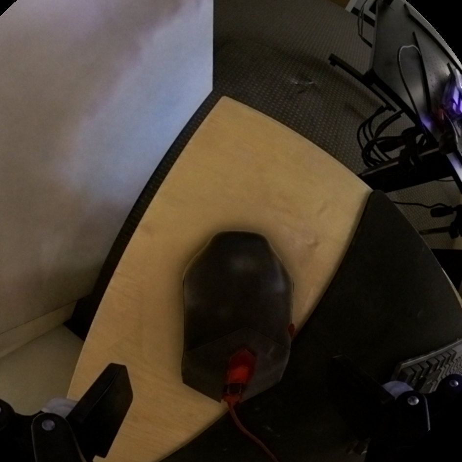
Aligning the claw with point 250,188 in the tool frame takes 1.7 cm right and 9.4 cm up.
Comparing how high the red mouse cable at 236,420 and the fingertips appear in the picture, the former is lower.
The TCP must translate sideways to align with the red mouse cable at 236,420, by 1.2 cm right.
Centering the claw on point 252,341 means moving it 1.2 cm right and 1.0 cm up.
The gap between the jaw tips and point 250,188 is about 10.7 cm.
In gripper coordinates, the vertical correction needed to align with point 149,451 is 17.4 cm down.
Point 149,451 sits 19.5 cm from the gripper's fingertips.
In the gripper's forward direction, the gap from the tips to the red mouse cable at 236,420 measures 4.0 cm.
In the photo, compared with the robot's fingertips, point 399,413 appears lower.
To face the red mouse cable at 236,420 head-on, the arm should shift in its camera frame down.
